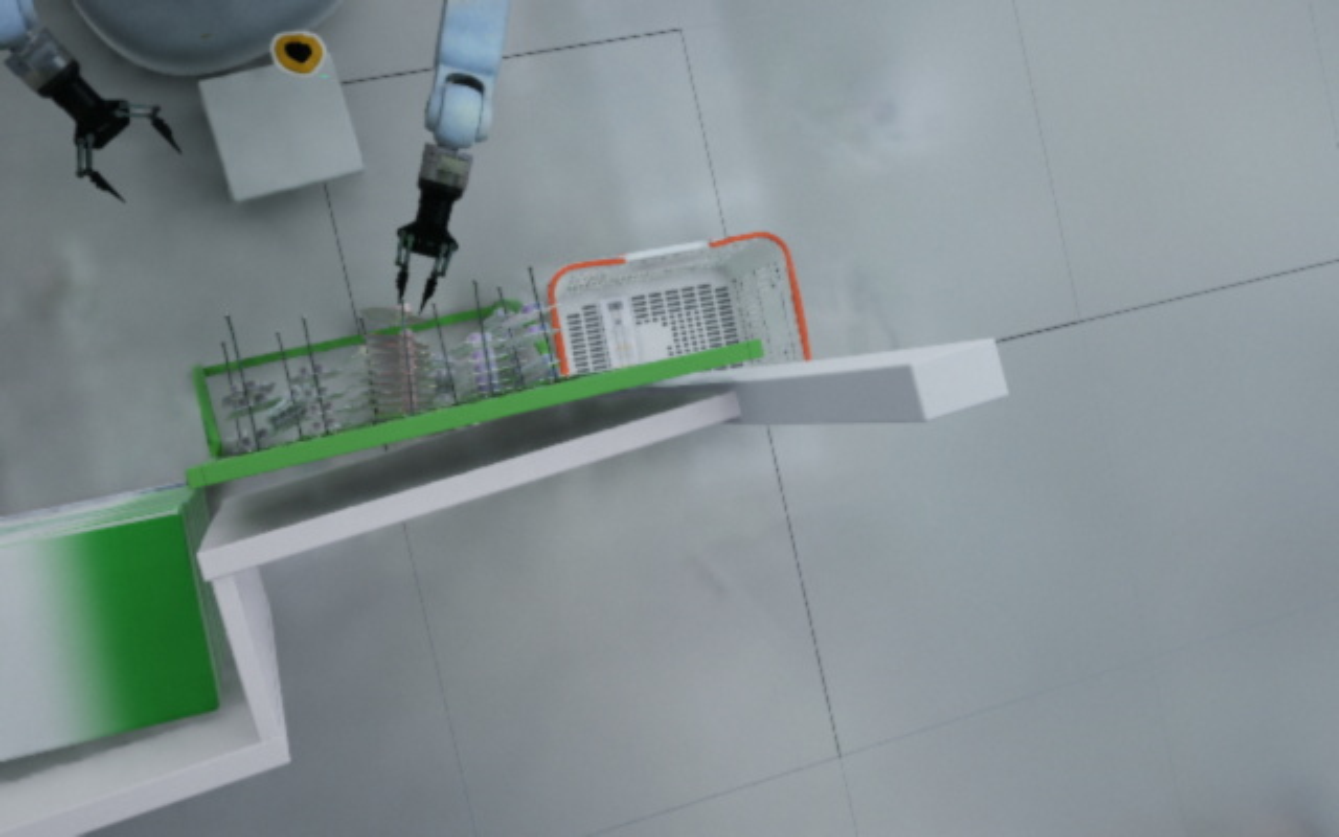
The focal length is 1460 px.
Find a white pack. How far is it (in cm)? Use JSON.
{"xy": [622, 344], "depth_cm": 305.4}
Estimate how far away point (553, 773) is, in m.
3.02
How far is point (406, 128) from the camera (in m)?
2.95
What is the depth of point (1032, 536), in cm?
333.8
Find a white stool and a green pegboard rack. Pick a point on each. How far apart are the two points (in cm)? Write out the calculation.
White stool: pixel (291, 137), depth ≈ 270.9 cm
Green pegboard rack: pixel (208, 425), depth ≈ 244.7 cm
Gap in the image plane ≈ 53.9 cm
Depth gap = 270.9 − 244.7 = 26.2 cm
Total distance = √(gap in the image plane² + depth gap²) = √(53.9² + 26.2²) = 59.9 cm
